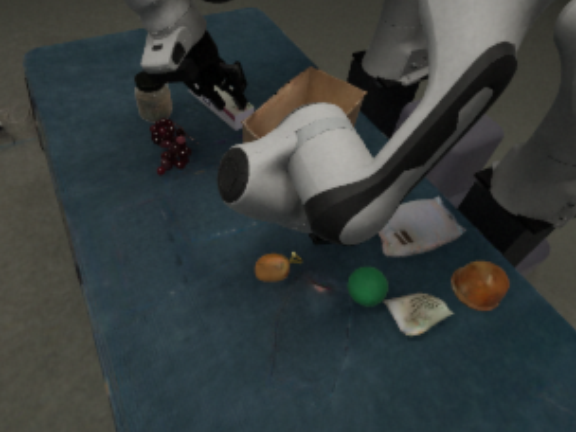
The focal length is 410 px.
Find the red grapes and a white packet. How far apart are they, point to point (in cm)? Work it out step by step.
Red grapes: pixel (158, 129), depth ≈ 90.9 cm
White packet: pixel (419, 307), depth ≈ 67.7 cm
Difference in the image plane ≈ 59.1 cm
Depth difference = 90.9 − 67.7 = 23.2 cm
Straight-line distance = √(difference in the image plane² + depth difference²) = √(59.1² + 23.2²) = 63.5 cm
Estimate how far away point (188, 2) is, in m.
0.63
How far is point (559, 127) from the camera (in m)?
0.70
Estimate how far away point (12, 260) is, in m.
1.58
